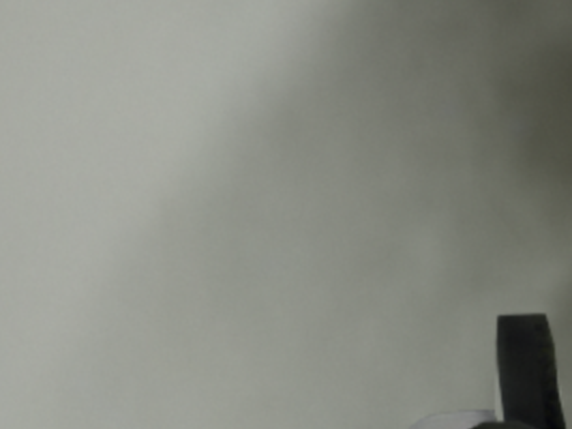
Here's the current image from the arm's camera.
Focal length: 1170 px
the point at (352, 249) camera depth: 28 cm
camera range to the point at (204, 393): 28 cm
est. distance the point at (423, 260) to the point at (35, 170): 10 cm
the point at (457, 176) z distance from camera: 28 cm
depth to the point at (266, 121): 29 cm
